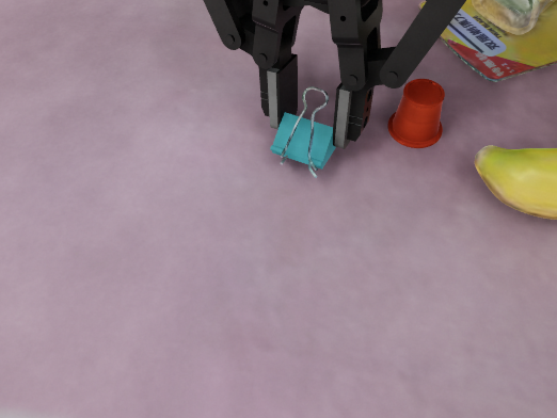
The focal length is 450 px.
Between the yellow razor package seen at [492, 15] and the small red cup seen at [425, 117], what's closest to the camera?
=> The small red cup
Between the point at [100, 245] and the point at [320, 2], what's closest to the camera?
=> The point at [320, 2]
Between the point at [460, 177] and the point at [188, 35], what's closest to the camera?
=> The point at [460, 177]
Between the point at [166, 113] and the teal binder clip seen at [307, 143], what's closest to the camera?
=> The teal binder clip seen at [307, 143]
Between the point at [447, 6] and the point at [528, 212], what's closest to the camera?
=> The point at [447, 6]
